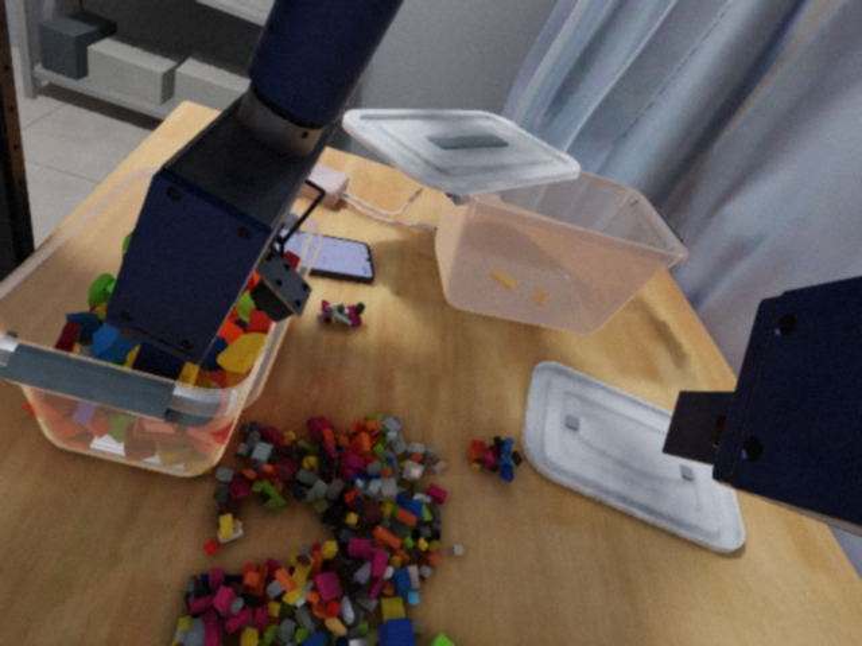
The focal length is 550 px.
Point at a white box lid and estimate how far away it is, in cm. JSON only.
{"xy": [562, 443], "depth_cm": 59.1}
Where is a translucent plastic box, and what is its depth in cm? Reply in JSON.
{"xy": [579, 244], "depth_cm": 64.9}
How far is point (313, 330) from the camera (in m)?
0.594
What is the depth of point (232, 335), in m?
0.411
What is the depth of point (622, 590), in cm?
48.4
